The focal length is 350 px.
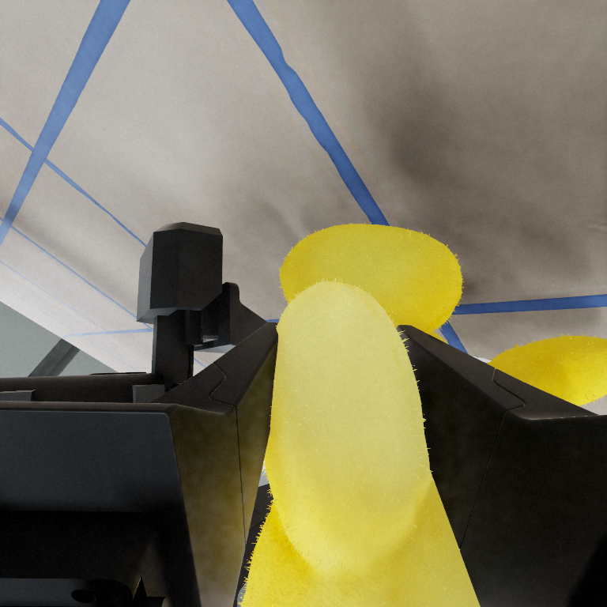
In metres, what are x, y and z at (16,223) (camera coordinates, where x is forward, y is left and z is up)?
(0.446, 0.366, 0.102)

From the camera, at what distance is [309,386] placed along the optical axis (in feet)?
0.276

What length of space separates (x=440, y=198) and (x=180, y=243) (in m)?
0.125

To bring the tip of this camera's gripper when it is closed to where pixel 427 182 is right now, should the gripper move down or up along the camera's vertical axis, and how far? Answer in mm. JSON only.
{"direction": "up", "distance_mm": 70}

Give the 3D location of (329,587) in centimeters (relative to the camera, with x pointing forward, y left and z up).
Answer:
(8.6, -0.6, -7.0)

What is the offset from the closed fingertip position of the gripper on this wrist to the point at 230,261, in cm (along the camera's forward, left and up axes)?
(19.3, 7.2, 4.8)

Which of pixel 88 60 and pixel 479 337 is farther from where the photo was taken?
pixel 479 337

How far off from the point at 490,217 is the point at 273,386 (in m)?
0.141

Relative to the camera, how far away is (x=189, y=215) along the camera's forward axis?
0.274 metres

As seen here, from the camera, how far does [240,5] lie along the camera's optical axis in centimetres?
14.1

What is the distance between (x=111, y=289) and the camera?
1.657ft

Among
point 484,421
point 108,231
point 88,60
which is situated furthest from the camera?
point 108,231

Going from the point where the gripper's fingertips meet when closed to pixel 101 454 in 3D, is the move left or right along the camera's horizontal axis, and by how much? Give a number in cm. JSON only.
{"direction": "left", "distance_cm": 3.0}

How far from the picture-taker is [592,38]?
108 mm

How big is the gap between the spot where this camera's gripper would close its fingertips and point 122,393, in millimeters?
86

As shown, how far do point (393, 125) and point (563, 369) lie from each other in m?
0.128

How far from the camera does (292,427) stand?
85mm

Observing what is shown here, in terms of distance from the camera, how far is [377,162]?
0.172m

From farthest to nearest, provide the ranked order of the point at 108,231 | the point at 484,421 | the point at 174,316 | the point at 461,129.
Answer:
the point at 108,231 > the point at 174,316 > the point at 461,129 > the point at 484,421

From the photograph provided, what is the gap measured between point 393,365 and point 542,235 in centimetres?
13.3

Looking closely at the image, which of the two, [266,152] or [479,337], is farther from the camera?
[479,337]

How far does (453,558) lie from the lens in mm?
79

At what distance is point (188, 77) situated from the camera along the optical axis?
0.176m

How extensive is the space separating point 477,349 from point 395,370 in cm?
20.9

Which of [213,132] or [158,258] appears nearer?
[158,258]

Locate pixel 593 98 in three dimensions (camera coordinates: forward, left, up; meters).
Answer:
(0.119, -0.099, 0.070)

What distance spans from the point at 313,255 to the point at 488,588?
0.123m
